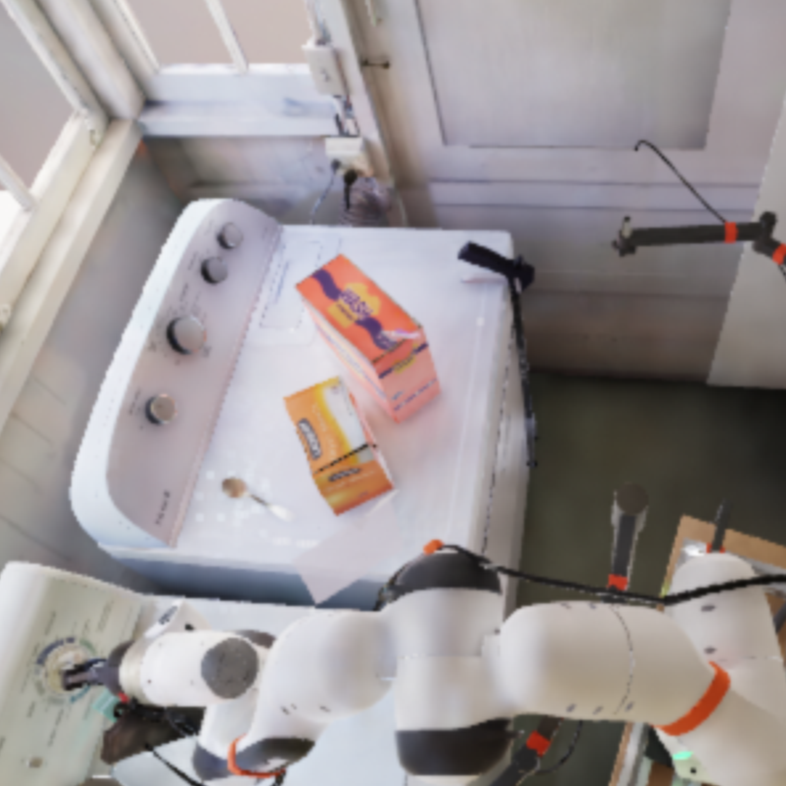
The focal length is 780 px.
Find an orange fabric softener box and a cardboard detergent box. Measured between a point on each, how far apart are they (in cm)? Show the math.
Orange fabric softener box: pixel (342, 469), depth ≈ 124.5 cm
Cardboard detergent box: pixel (361, 308), depth ≈ 130.9 cm
Difference across the image ≈ 26.1 cm
Depth difference = 130.9 − 124.5 = 6.4 cm
Straight-line distance = √(difference across the image² + depth difference²) = √(26.1² + 6.4²) = 26.9 cm
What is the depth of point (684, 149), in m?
1.631
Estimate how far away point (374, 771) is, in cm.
112.9
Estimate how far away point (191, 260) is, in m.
1.486
